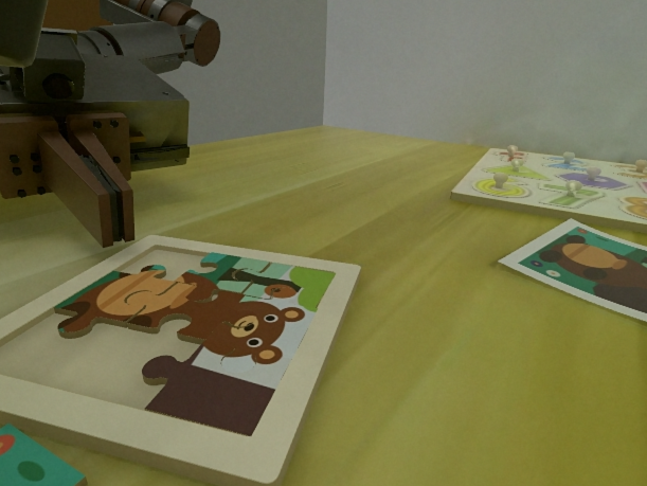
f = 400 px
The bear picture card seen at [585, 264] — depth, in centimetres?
20.0
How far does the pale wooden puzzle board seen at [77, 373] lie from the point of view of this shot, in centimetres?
11.6
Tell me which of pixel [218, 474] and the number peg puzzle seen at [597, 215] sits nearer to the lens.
pixel [218, 474]
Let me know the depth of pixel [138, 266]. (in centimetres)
17.8
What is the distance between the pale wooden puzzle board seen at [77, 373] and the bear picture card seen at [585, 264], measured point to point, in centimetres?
21.9
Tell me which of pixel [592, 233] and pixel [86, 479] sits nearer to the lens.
pixel [86, 479]
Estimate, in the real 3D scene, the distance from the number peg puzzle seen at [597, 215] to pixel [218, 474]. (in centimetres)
27.0
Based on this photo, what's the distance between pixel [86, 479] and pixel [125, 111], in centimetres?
19.4
